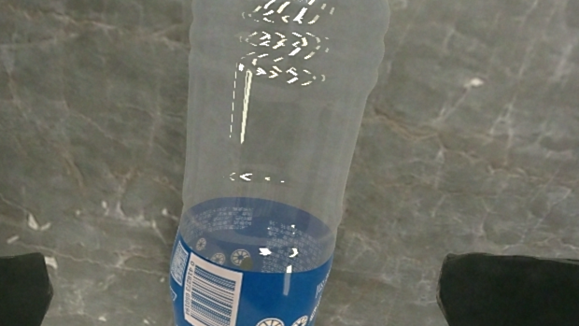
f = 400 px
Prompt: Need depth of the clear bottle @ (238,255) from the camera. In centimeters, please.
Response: around 13.8 centimeters

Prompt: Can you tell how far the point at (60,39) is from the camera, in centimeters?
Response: around 16.5 centimeters

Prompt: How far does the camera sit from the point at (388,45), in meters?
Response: around 0.178 meters

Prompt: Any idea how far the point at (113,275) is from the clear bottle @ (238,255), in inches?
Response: around 4.4 inches

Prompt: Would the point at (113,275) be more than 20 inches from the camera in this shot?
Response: no

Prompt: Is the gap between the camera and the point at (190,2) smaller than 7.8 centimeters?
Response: no

